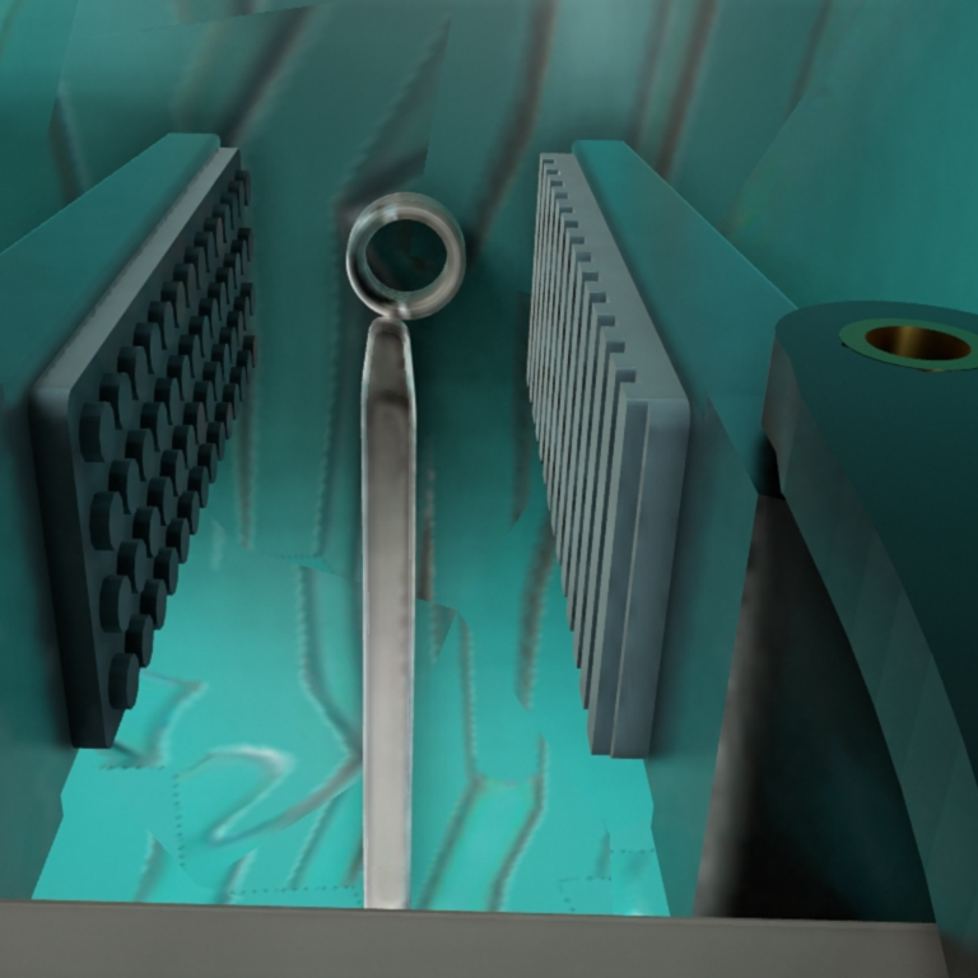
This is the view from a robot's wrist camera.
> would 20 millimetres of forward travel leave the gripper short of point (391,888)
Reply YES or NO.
NO
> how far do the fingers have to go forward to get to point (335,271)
Approx. 1.4 centimetres.
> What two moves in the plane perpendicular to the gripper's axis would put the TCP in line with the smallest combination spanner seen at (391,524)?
Move 0.1 centimetres left and 3.2 centimetres down.
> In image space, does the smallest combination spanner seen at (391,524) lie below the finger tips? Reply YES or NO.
YES.
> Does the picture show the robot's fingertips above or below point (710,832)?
In the picture, the robot's fingertips are above point (710,832).
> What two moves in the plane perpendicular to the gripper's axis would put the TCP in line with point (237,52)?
Go 1.5 centimetres left and 1.8 centimetres up.
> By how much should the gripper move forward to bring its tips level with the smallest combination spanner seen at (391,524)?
I'd say 1.0 centimetres.
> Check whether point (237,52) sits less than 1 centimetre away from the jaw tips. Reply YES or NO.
NO
